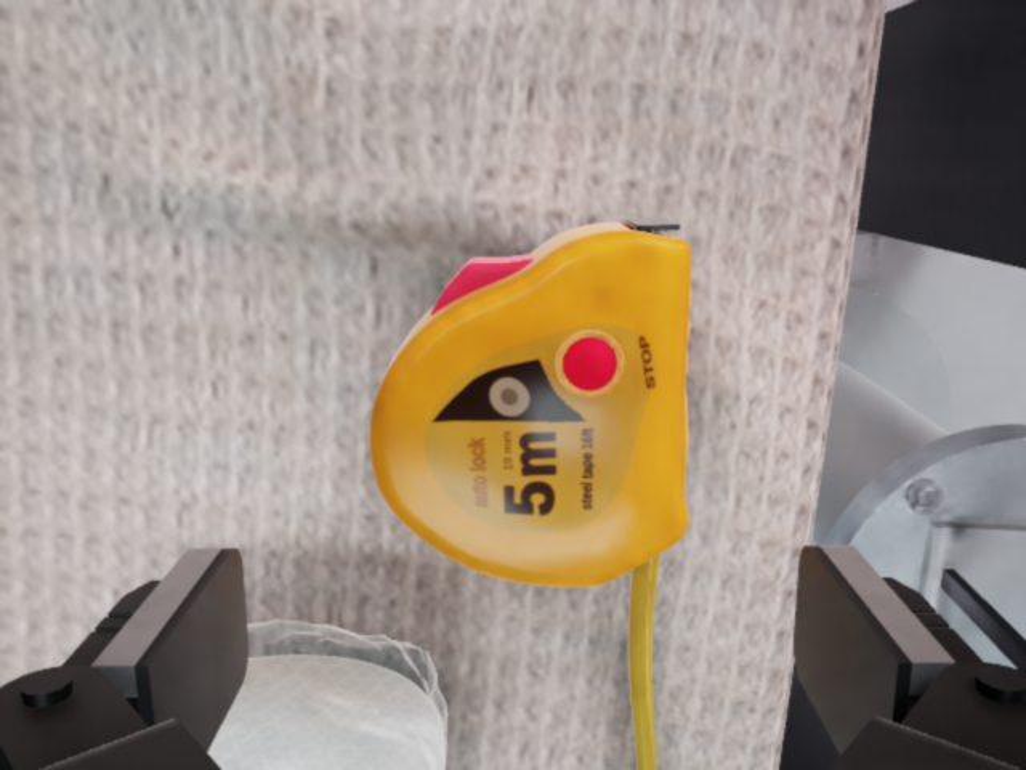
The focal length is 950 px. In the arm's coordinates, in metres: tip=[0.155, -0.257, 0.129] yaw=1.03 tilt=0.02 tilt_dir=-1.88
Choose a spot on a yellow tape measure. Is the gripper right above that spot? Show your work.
Yellow tape measure: at (549, 392)
Spot straight below the gripper: (522, 494)
Offset right in the image ≈ 0.005 m
Offset up in the image ≈ 0.022 m
Image right, in the arm's axes = (cos(yaw), sin(yaw)) = (cos(1.03), sin(1.03)) = (0.515, 0.857)
Image up, in the arm's axes = (-sin(yaw), cos(yaw)) = (-0.857, 0.515)
Move = offset right × image right + offset up × image up = 0.005 × (0.515, 0.857) + 0.022 × (-0.857, 0.515) = (-0.016, 0.016) m
Target = tip + move = (0.155, -0.257) + (-0.016, 0.016) = (0.139, -0.241) m
Length of the move = √((-0.016)² + 0.016²) = 0.023 m
Lined up (within 0.02 m)? 0.023 ≥ 0.02, so no
